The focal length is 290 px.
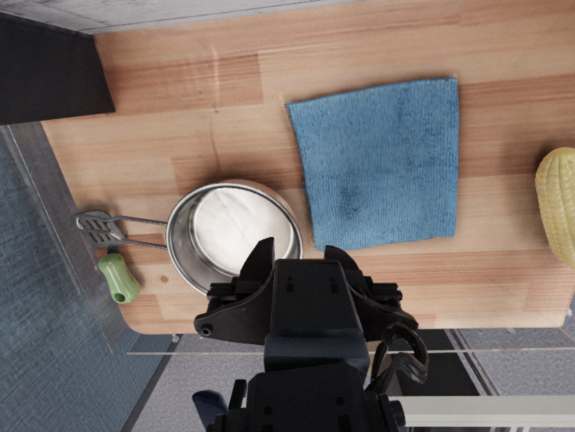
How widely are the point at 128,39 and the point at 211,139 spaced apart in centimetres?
7.7

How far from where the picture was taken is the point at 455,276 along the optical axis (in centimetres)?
23.6

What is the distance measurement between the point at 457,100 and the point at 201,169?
0.177 metres

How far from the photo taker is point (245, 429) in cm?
6.9

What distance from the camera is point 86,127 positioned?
0.686 ft

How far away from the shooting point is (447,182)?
0.654 feet

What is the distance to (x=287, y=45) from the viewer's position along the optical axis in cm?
18.0

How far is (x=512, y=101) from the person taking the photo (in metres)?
0.183

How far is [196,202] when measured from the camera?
0.733ft

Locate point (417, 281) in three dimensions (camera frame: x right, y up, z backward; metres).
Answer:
(0.108, -0.054, -0.241)

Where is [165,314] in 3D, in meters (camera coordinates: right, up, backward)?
(-0.116, -0.093, -0.275)

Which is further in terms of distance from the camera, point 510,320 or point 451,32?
point 510,320

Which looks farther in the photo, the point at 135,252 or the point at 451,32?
the point at 135,252

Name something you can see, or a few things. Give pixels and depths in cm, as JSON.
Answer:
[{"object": "silver metal pot", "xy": [225, 208], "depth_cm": 22.5}, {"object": "blue napkin", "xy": [407, 153], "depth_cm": 19.4}]

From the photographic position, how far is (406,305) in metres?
0.251

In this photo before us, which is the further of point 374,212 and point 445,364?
point 445,364

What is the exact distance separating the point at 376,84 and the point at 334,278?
0.136m

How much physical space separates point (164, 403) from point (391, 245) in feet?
4.385
